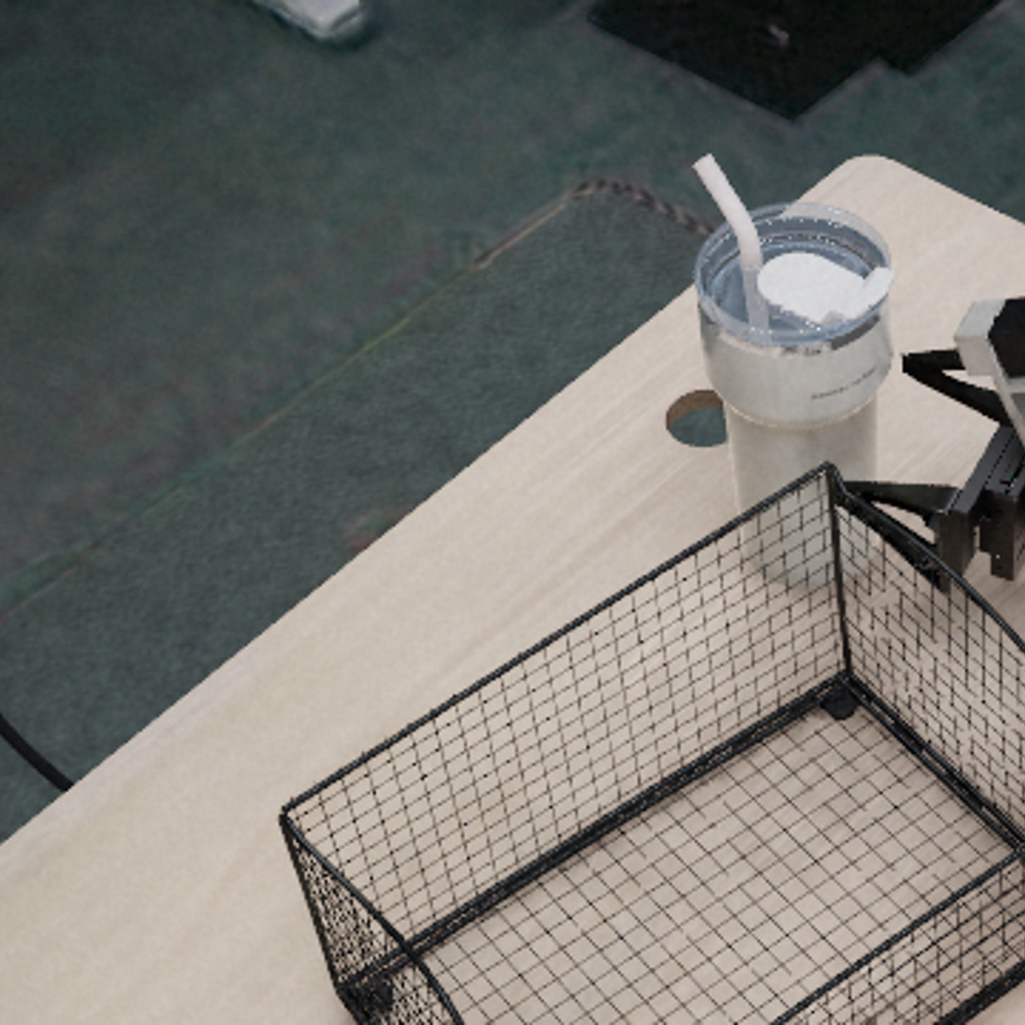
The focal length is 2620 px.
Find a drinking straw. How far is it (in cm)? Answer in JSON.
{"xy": [704, 166], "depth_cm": 132.7}
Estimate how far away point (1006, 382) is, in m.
1.286
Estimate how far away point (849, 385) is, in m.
1.330
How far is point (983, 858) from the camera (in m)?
1.310
